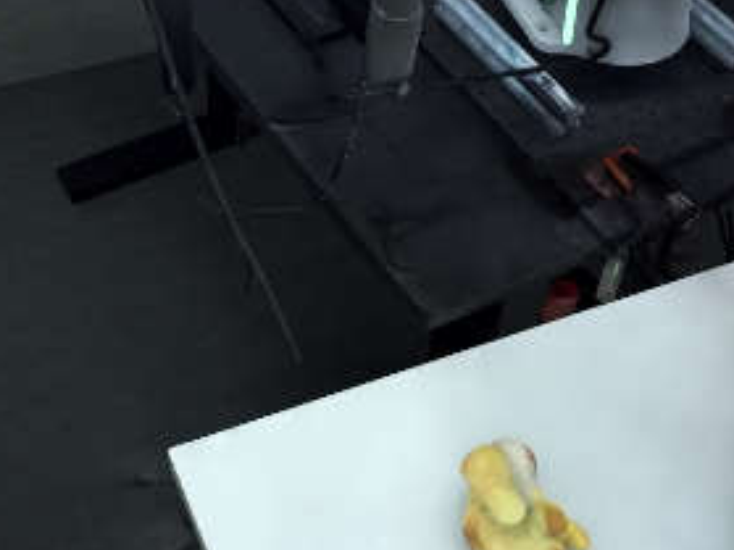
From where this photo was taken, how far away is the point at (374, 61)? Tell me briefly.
About 2.7ft.
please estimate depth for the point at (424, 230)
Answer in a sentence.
That's 3.7ft.
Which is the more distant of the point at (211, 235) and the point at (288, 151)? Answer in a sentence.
The point at (211, 235) is further.
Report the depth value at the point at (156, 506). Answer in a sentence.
The point at (156, 506) sits about 6.0ft away.
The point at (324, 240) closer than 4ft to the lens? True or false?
false
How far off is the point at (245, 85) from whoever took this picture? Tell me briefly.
4.0ft.
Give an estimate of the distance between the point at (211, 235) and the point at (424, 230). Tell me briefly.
Just about 3.6ft.
